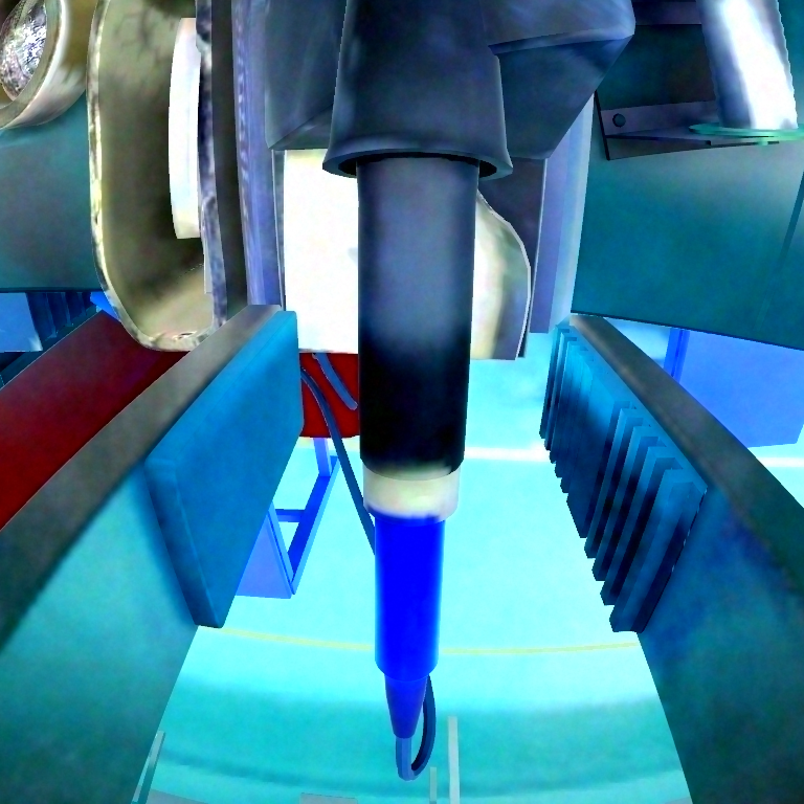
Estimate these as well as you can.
The white ring located at (183, 123) sits 10.8 centimetres from the gripper's fingertips.
To reach the blue cord located at (313, 386), the hand has to go left.
To center on the surface at (66, 141), the arm must translate left.
In the wrist camera frame, the gripper points at the blue cord located at (313, 386) by going down.
The surface at (224, 105) sits 11.8 centimetres from the gripper's fingertips.
The gap between the jaw tips and the surface at (794, 260) is about 28.6 centimetres.
The approach-axis offset between the TCP and the blue cord located at (313, 386) is 15.5 centimetres.
